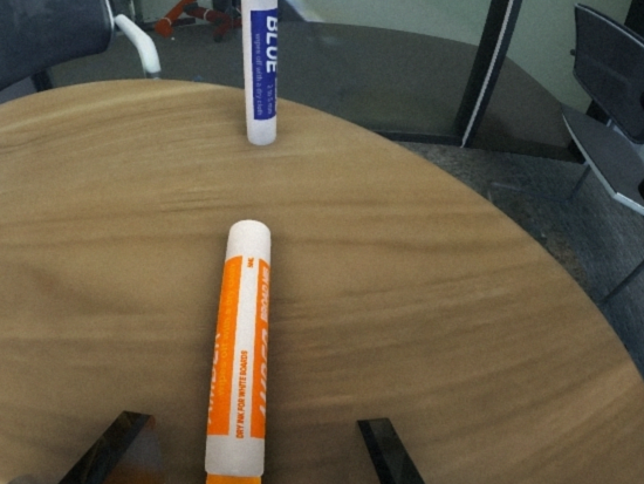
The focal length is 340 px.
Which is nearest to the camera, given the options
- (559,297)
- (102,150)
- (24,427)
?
(24,427)

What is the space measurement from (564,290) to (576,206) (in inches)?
67.98

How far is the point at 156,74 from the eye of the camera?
0.439 m

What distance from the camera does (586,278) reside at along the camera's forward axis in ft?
3.632

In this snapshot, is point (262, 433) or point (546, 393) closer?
point (262, 433)

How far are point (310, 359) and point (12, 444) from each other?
0.124m

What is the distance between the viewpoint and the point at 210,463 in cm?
7.7

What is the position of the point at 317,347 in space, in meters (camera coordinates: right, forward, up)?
(-0.001, 0.119, -0.038)

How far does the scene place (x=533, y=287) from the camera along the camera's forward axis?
14.7cm

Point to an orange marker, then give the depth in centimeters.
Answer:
(249,260), 11.8 centimeters

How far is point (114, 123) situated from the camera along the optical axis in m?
0.197

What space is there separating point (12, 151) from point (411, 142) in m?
1.530

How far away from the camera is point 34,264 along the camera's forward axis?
0.121 meters

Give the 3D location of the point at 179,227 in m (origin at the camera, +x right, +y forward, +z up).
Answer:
(-0.065, 0.146, 0.006)

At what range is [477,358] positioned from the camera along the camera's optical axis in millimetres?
122

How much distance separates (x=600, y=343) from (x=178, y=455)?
195 mm

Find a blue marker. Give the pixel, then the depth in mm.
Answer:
(254, 68), 151 mm

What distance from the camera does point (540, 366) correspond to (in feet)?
0.396
